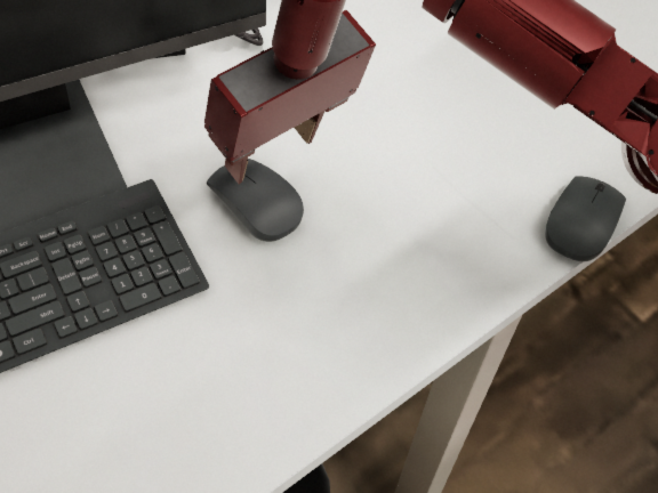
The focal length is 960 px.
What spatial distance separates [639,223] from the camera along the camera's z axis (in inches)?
39.44

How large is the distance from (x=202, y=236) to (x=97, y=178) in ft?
0.423

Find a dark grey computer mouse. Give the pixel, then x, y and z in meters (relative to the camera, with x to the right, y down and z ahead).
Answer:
[576,221], at (0.241, -0.024, 0.948)

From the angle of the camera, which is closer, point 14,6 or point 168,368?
point 14,6

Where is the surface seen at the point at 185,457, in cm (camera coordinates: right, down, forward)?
(-12.2, 17.9, 80.9)

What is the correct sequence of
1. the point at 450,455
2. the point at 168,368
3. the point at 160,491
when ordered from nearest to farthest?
the point at 160,491 → the point at 168,368 → the point at 450,455

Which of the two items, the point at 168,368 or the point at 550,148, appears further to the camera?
the point at 550,148

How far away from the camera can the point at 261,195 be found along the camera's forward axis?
93.7 cm

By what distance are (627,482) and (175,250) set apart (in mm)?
1061

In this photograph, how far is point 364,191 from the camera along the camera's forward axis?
99.1 cm

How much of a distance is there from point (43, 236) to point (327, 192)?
0.286 meters

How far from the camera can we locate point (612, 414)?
1.721 meters

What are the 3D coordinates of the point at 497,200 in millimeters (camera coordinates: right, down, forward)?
(173, -48, 997)

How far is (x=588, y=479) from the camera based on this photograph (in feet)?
5.401

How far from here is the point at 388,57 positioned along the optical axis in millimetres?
1108

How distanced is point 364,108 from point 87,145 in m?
0.303

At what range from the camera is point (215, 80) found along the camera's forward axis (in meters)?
0.767

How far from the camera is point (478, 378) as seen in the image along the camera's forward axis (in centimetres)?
112.3
